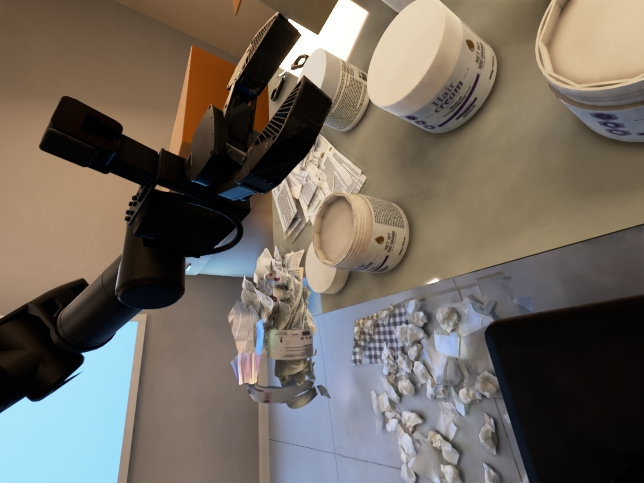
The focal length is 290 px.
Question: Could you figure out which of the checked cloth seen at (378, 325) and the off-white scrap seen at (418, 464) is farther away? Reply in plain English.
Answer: Of the checked cloth seen at (378, 325) and the off-white scrap seen at (418, 464), the camera is farther from the checked cloth.

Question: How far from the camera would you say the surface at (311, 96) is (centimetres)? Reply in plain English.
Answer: Along the camera's viewing axis, the surface at (311, 96) is 18.8 cm out.

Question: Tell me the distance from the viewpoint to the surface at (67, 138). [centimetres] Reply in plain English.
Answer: The surface at (67, 138) appears at a camera distance of 21.0 cm.

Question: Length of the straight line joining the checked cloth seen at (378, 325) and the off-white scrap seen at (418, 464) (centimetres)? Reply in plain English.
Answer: distance from the checked cloth seen at (378, 325) to the off-white scrap seen at (418, 464) is roughly 54.7 cm

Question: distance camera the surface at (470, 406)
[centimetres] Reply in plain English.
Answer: In this image, the depth of the surface at (470, 406) is roughly 101.0 cm.

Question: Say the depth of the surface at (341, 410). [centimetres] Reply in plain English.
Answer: Seen from the camera, the surface at (341, 410) lies at a depth of 158.4 cm.

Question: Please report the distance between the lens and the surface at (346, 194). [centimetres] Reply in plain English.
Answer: The picture puts the surface at (346, 194) at a depth of 34.7 cm.

